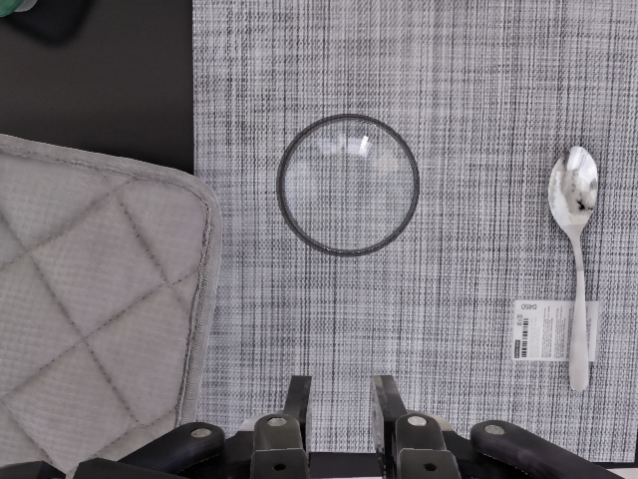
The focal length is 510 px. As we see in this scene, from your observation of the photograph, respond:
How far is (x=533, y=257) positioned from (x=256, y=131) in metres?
0.22

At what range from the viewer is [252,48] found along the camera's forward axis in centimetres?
36.0

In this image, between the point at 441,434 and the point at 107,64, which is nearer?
the point at 441,434

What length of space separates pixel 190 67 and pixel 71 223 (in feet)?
0.51

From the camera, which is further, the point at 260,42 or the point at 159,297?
the point at 260,42

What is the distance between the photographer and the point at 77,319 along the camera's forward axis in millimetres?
262

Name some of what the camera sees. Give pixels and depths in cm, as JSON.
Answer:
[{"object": "clear stemless glass", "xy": [357, 163], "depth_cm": 35.9}, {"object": "silver spoon", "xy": [570, 187], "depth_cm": 35.8}]

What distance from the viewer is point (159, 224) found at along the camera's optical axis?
0.855ft

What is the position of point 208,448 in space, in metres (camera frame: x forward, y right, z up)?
(0.124, -0.027, -0.050)

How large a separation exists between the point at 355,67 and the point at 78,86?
0.649ft

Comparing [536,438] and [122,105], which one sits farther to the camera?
[122,105]

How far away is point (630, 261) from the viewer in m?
0.37

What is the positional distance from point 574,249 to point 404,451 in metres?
0.29

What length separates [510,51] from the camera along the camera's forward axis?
354 mm

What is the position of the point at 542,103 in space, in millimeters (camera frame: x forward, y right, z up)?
(357, 156, 95)

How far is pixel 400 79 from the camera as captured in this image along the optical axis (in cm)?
35.9

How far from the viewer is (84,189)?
0.26 m

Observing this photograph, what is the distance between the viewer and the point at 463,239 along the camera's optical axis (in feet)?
1.21
